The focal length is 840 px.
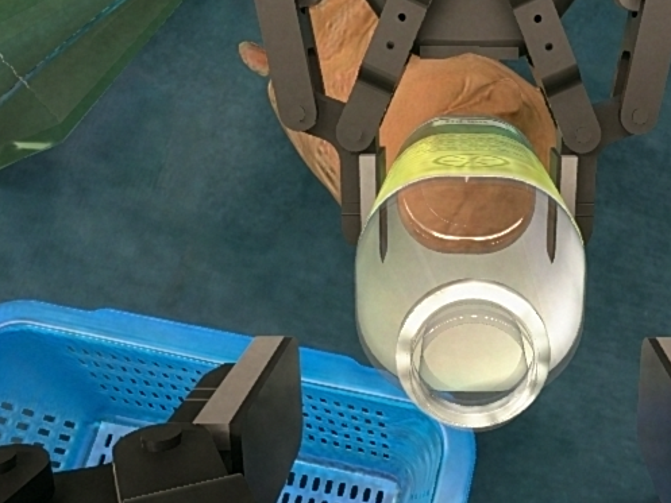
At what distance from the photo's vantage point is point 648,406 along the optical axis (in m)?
0.139

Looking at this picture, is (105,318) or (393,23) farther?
(105,318)

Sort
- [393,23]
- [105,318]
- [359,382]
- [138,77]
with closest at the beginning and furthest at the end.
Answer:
[393,23] → [359,382] → [105,318] → [138,77]

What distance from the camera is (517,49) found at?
0.259 m

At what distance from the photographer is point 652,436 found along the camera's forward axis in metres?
0.135

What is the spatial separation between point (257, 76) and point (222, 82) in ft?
0.079

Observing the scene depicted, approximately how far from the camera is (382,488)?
0.487 metres

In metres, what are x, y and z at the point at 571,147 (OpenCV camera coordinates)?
(0.076, -0.034, 0.263)

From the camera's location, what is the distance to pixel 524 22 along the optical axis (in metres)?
0.250

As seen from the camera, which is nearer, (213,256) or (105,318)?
(105,318)

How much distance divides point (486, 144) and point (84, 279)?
369 mm

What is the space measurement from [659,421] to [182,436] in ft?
0.242

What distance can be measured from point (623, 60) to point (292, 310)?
1.016ft

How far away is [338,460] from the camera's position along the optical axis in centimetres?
49.5

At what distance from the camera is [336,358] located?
41.6 centimetres

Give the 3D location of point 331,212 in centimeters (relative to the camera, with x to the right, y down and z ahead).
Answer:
(-0.2, -2.5, 55.7)

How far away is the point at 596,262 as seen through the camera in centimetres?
52.0

